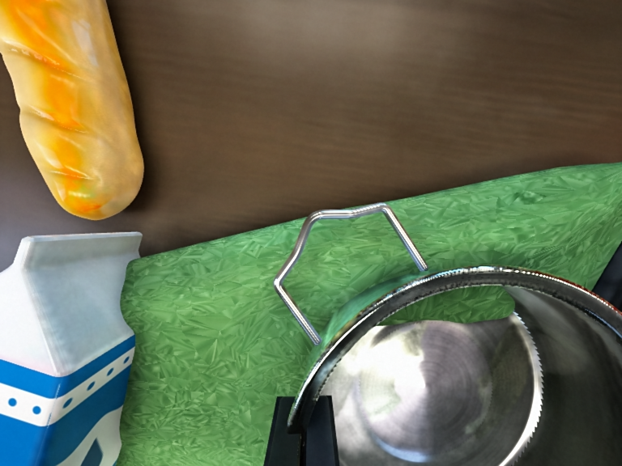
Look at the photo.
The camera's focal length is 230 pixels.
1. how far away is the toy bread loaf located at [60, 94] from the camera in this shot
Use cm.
The depth is 7.6 centimeters.
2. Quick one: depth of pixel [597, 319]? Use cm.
It's 5.5 centimeters away.
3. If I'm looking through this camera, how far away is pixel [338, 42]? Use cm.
9.7 centimeters.
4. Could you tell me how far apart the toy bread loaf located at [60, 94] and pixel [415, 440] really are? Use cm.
It's about 16.9 centimeters.
